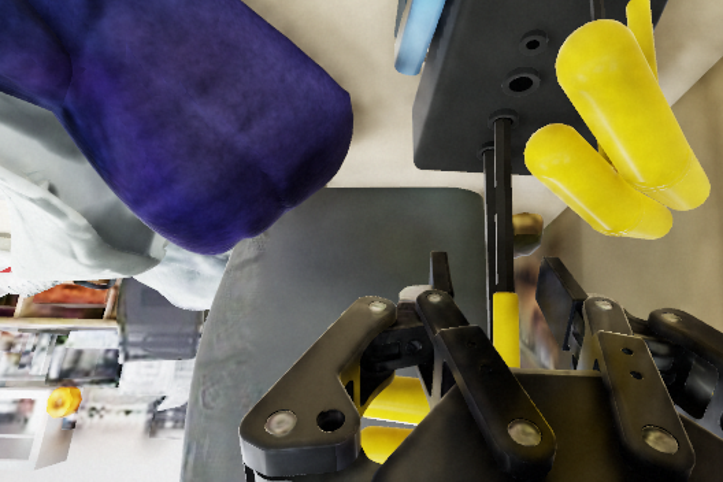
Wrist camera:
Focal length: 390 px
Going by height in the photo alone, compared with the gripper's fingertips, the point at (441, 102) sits higher.
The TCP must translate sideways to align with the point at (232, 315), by 19.8 cm left.
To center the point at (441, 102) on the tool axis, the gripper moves 2.1 cm left and 7.0 cm up.
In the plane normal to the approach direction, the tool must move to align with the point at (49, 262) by 20.3 cm left and 0.1 cm up.
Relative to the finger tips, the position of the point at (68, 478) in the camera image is lower.
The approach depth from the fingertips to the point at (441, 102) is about 3.9 cm.
